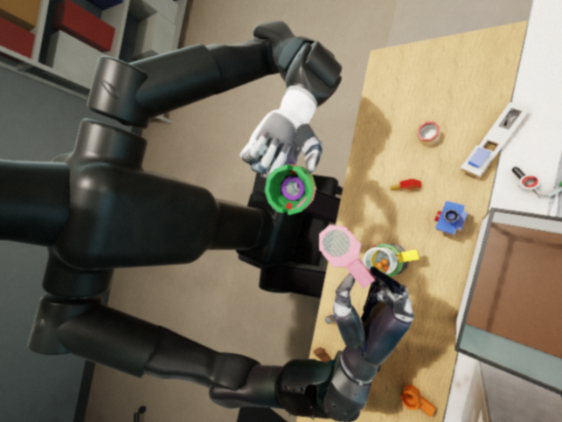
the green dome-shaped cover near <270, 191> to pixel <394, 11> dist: 156.3 cm
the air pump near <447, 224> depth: 42.9 cm
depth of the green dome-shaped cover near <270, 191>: 34.5 cm
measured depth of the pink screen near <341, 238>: 32.1 cm
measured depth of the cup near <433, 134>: 51.7 cm
